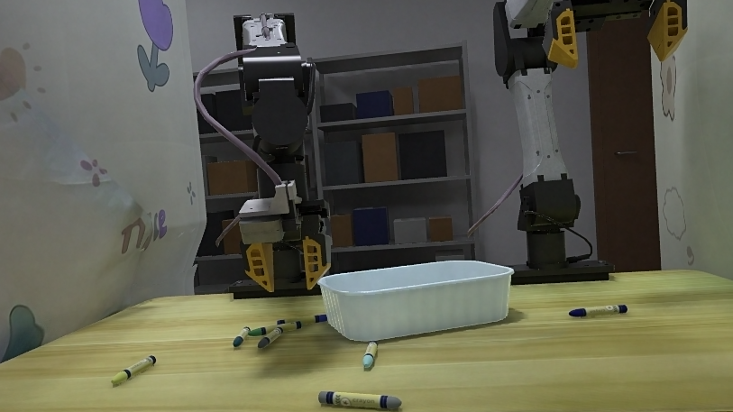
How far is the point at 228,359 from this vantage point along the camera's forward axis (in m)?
0.632

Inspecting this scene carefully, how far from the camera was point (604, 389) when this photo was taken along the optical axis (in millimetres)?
472

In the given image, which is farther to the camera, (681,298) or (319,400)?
(681,298)

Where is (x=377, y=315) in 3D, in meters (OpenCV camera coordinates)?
(0.012, 0.128, 0.660)

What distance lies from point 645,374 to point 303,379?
0.309 meters

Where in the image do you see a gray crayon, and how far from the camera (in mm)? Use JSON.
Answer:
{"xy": [374, 399], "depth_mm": 459}

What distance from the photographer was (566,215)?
925 mm

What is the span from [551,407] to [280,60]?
1.496 ft

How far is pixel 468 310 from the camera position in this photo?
699 millimetres

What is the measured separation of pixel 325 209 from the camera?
64.6 cm

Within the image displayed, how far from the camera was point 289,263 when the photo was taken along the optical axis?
3.263 feet

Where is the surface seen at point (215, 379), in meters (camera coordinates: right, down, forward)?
(-0.153, 0.176, 0.562)

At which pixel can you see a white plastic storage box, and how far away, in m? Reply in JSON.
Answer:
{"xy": [415, 305], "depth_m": 0.674}

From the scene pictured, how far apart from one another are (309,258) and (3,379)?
368 mm

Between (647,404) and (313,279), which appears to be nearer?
(647,404)

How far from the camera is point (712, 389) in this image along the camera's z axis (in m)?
0.456

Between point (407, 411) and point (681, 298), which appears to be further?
point (681, 298)

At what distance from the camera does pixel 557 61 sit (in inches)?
27.69

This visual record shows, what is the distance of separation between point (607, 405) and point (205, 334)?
0.514 metres
